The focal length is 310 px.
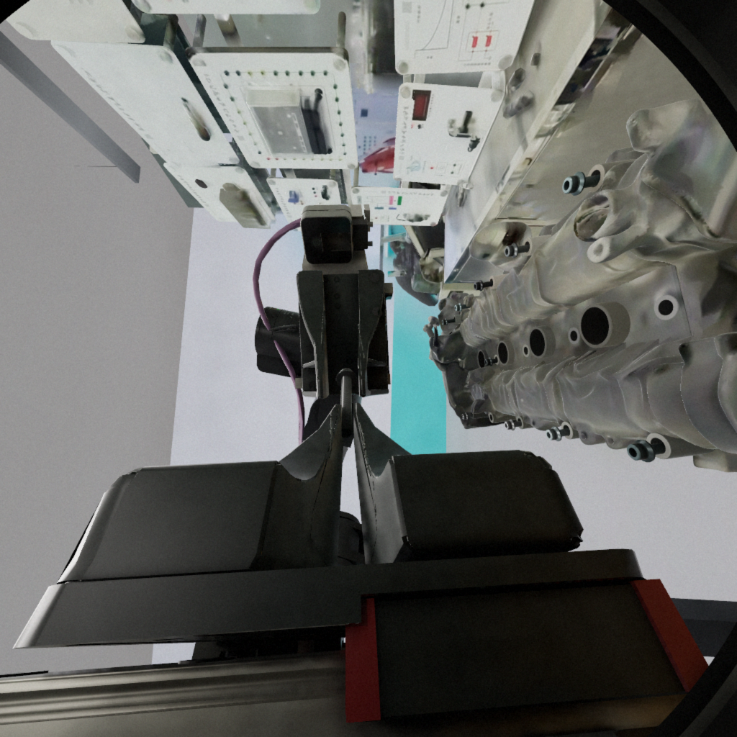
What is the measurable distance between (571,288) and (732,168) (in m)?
0.096

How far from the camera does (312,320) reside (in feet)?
0.728

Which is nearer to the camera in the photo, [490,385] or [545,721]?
[545,721]

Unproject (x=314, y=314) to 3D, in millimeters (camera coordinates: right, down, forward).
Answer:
(-40, -40, 227)

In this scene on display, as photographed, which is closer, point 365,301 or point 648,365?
point 648,365

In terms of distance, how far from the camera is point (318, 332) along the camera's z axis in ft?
0.691

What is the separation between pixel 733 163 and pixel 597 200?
45mm

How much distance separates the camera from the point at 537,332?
30.5 centimetres

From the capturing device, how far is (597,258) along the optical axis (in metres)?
0.157

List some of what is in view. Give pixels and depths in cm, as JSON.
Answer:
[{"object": "dark grey bolt", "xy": [346, 383], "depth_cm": 16.9}]

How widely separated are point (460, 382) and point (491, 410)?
0.349 ft

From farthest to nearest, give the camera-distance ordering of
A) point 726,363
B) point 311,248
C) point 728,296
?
point 311,248
point 728,296
point 726,363

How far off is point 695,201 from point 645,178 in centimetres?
2.2

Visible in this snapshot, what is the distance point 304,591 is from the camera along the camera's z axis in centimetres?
2.8

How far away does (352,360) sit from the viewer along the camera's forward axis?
254mm

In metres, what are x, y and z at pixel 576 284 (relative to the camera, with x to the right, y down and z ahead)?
(0.144, -0.058, 0.214)

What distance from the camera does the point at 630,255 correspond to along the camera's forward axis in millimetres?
174

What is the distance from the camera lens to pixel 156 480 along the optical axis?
3.6cm
